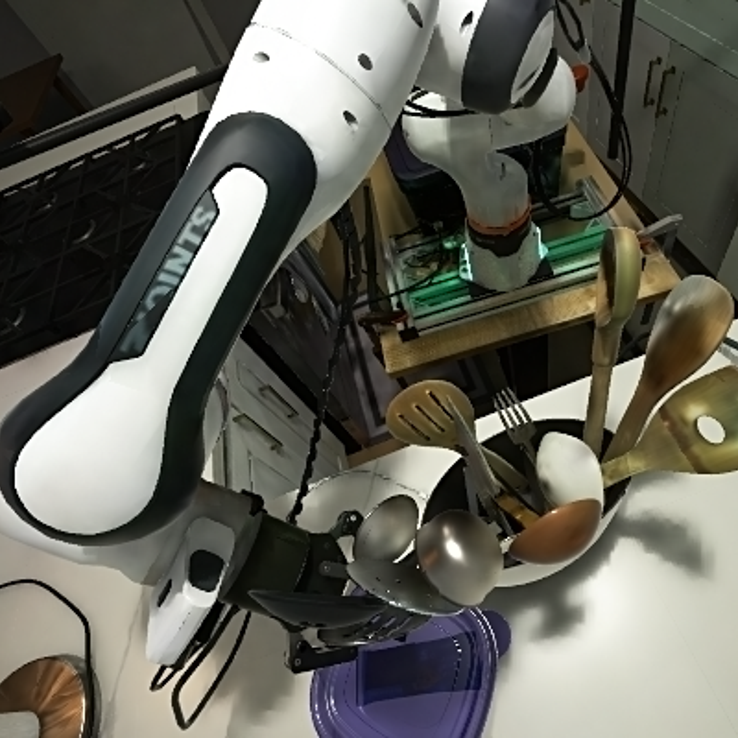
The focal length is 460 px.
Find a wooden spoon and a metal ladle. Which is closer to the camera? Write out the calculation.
Wooden spoon: at (690, 340), depth ≈ 35.5 cm
Metal ladle: at (476, 567), depth ≈ 27.7 cm
Comparison: 27.7 < 35.5
Answer: metal ladle
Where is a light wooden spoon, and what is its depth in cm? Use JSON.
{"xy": [716, 397], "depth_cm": 29.9}
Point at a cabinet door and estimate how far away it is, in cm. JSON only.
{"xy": [714, 192], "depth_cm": 142.5}
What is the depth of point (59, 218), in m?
1.228
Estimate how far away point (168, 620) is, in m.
0.303
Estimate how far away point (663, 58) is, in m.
1.416
